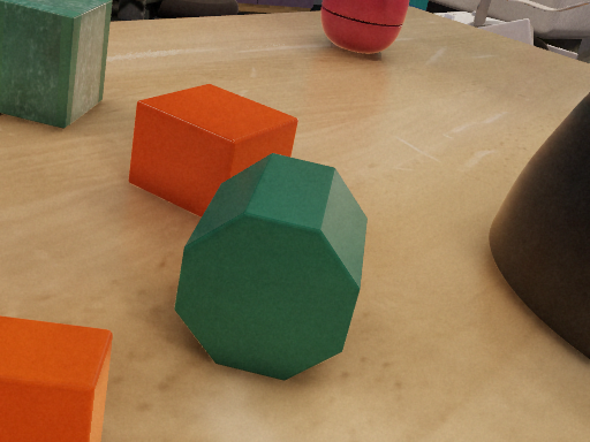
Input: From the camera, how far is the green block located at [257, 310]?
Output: About 6.4 inches.
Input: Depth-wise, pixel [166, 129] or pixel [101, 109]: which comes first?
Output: Pixel [166, 129].
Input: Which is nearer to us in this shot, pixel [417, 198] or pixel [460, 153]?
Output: Pixel [417, 198].
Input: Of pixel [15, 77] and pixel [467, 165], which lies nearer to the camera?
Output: Pixel [15, 77].
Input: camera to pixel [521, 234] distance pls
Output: About 9.2 inches.
